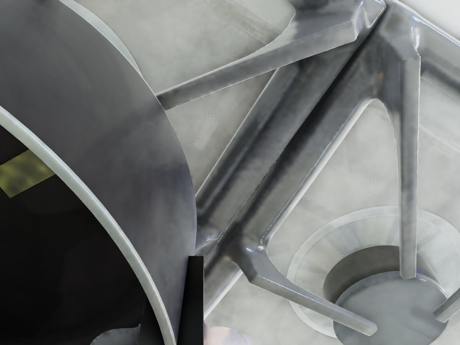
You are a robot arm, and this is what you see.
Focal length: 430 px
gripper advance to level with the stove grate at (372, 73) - 7.2 centimetres
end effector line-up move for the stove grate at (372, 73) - 7.7 centimetres right / 4.8 centimetres up
